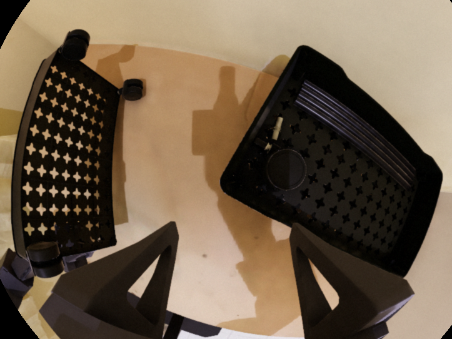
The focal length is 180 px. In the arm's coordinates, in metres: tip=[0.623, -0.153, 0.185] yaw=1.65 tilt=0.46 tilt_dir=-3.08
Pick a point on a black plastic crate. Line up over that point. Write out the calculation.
Black plastic crate: pixel (97, 232)
Going straight down, the gripper lands at: (234, 192)
Error right in the picture ~ -0.227 m
Error up in the picture ~ -0.070 m
Picture right, in the arm's axes = (cos(yaw), sin(yaw)) = (cos(1.65), sin(1.65)) = (-0.079, 0.997)
Picture up, in the arm's axes = (-sin(yaw), cos(yaw)) = (-0.997, -0.079)
Move = error right * picture right + error up * picture up = -0.227 * (-0.079, 0.997) + (-0.070) * (-0.997, -0.079) = (0.088, -0.221) m
New position = tip + move = (0.623, -0.153) + (0.088, -0.221) = (0.711, -0.374) m
Distance to move = sqrt(0.088**2 + (-0.221)**2) = 0.238 m
Lined up before moving (within 0.02 m)? 0.238 >= 0.02, so no
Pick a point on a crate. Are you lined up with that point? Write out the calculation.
Crate: pixel (329, 82)
Going straight down, the gripper lands at: (234, 192)
Error right in the picture ~ 0.124 m
Error up in the picture ~ 0.157 m
Picture right, in the arm's axes = (cos(yaw), sin(yaw)) = (cos(1.65), sin(1.65)) = (-0.079, 0.997)
Picture up, in the arm's axes = (-sin(yaw), cos(yaw)) = (-0.997, -0.079)
Move = error right * picture right + error up * picture up = 0.124 * (-0.079, 0.997) + 0.157 * (-0.997, -0.079) = (-0.166, 0.111) m
New position = tip + move = (0.623, -0.153) + (-0.166, 0.111) = (0.457, -0.042) m
Distance to move = sqrt((-0.166)**2 + 0.111**2) = 0.200 m
Lined up (within 0.02 m)? 0.200 >= 0.02, so no
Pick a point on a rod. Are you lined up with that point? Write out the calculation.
Rod: pixel (381, 146)
Going straight down, the gripper lands at: (234, 192)
Error right in the picture ~ 0.217 m
Error up in the picture ~ 0.076 m
Picture right, in the arm's axes = (cos(yaw), sin(yaw)) = (cos(1.65), sin(1.65)) = (-0.079, 0.997)
Picture up, in the arm's axes = (-sin(yaw), cos(yaw)) = (-0.997, -0.079)
Move = error right * picture right + error up * picture up = 0.217 * (-0.079, 0.997) + 0.076 * (-0.997, -0.079) = (-0.093, 0.210) m
New position = tip + move = (0.623, -0.153) + (-0.093, 0.210) = (0.530, 0.057) m
Distance to move = sqrt((-0.093)**2 + 0.210**2) = 0.230 m
Lined up (within 0.02 m)? 0.230 >= 0.02, so no
